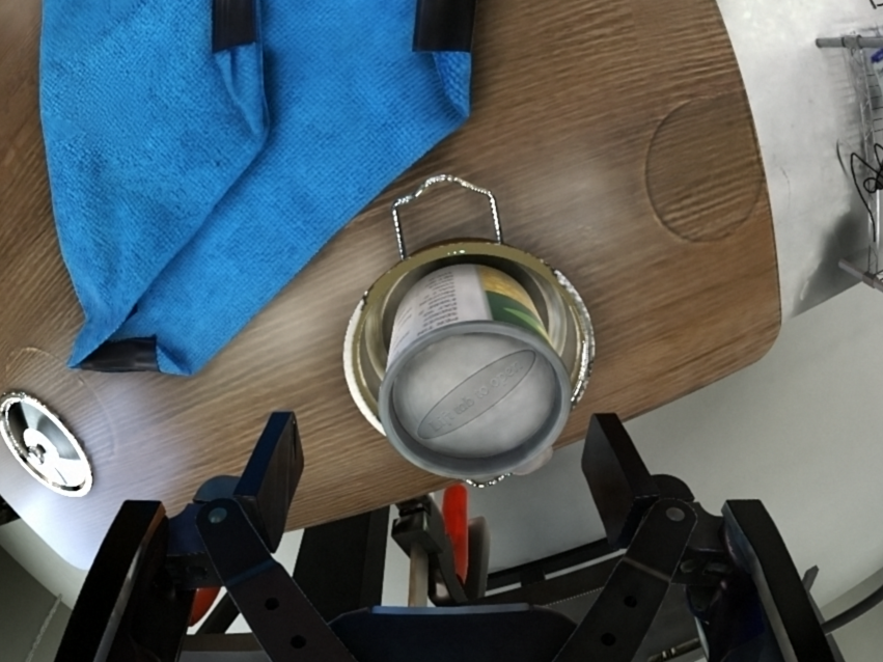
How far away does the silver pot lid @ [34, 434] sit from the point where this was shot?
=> 24.2 cm
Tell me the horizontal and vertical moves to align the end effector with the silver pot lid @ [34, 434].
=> left: 28.7 cm; down: 8.1 cm
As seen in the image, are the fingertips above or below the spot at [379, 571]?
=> above
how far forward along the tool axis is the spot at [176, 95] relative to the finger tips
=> 5.7 cm
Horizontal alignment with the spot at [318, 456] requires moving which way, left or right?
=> left
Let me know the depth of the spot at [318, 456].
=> 24.2 cm
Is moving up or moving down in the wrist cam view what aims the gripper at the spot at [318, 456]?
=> down
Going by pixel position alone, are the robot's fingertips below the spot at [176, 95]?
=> yes
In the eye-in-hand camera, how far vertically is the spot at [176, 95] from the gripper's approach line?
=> up: 10.9 cm
